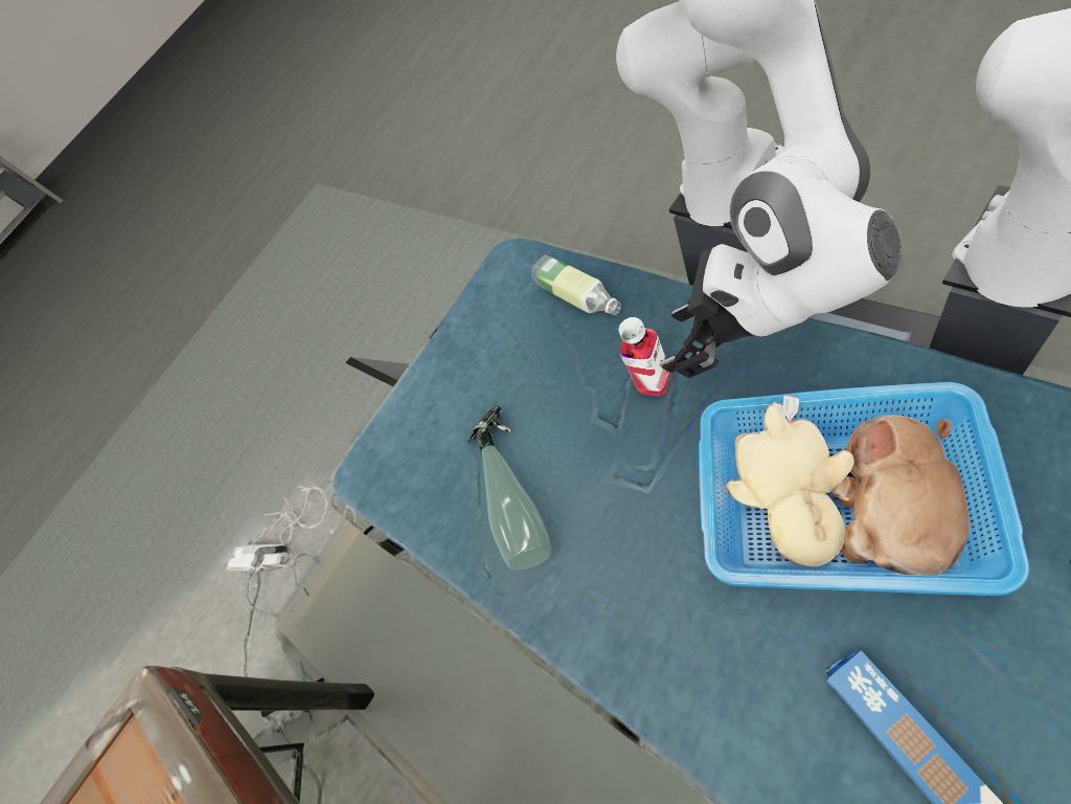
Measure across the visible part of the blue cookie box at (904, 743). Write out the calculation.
Physical span ≈ 5.6 cm
Endpoints: (891, 756), (928, 723)
Span in the image = √((928 − 891)² + (756 − 723)²) = 50 px
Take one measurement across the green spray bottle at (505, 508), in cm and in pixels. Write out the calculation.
Physical span ≈ 7.3 cm
Endpoints: (488, 516), (529, 498)
Span in the image = √((529 − 488)² + (516 − 498)²) = 45 px
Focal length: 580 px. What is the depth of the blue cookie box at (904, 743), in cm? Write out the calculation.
Distance = focal length × physical span / span in the image = 580 × 5.6 / 50 = 65.0 cm
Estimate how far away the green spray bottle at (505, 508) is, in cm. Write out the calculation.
Distance = focal length × physical span / span in the image = 580 × 7.3 / 45 = 94.1 cm
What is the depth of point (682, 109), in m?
0.930
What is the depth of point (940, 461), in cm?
74.3
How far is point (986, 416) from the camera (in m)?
0.722
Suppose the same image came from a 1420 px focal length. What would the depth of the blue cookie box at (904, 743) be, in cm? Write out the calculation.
Distance = focal length × physical span / span in the image = 1420 × 5.6 / 50 = 159.0 cm
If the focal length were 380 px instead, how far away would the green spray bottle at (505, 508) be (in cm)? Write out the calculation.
Distance = focal length × physical span / span in the image = 380 × 7.3 / 45 = 61.6 cm
